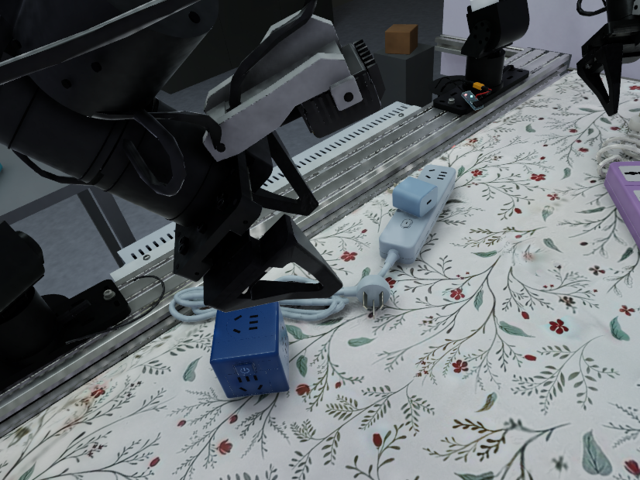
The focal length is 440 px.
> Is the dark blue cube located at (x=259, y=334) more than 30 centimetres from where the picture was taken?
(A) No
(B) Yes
(B)
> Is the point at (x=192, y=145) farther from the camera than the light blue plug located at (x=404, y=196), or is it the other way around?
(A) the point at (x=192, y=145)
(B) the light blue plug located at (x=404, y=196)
(B)
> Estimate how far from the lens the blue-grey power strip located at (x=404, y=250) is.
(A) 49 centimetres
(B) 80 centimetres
(A)
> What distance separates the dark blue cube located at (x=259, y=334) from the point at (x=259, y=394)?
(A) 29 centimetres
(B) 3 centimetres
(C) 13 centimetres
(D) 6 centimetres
(D)
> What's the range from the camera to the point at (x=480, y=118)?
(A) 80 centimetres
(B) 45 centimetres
(A)
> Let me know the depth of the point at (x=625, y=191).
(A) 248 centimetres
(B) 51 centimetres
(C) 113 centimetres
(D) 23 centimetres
(B)
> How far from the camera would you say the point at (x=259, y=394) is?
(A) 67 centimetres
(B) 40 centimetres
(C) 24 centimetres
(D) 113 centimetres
(B)
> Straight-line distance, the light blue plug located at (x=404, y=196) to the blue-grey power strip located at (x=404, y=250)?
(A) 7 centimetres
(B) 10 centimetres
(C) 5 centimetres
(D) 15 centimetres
(A)
